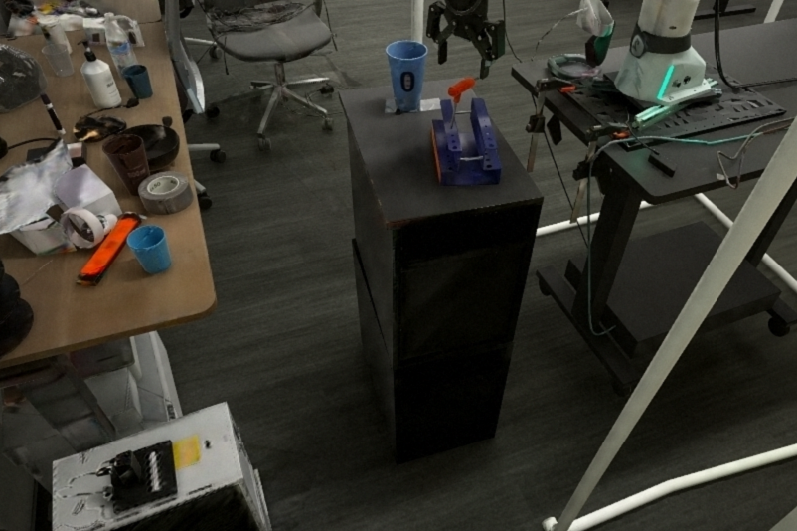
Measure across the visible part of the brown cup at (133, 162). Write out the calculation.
True size ≈ 11.9 cm
Edges: (117, 136), (144, 179)
Apparent size = √((144 − 117)² + (179 − 136)²) = 51 px
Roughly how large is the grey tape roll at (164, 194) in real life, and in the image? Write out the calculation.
True size ≈ 11.5 cm
Edges: (142, 201), (189, 185)
Apparent size = √((189 − 142)² + (201 − 185)²) = 50 px
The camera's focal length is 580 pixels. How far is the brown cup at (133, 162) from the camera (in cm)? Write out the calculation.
Depth = focal length × true size / apparent size = 580 × 11.9 / 51 = 135.3 cm
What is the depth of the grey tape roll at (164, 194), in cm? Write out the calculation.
Depth = focal length × true size / apparent size = 580 × 11.5 / 50 = 133.4 cm
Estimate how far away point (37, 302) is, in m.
1.232
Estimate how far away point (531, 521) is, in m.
1.682
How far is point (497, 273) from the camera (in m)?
1.300
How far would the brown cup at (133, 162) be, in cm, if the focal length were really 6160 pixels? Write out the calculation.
Depth = focal length × true size / apparent size = 6160 × 11.9 / 51 = 1437.3 cm
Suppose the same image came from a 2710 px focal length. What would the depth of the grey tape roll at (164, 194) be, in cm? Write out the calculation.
Depth = focal length × true size / apparent size = 2710 × 11.5 / 50 = 623.3 cm
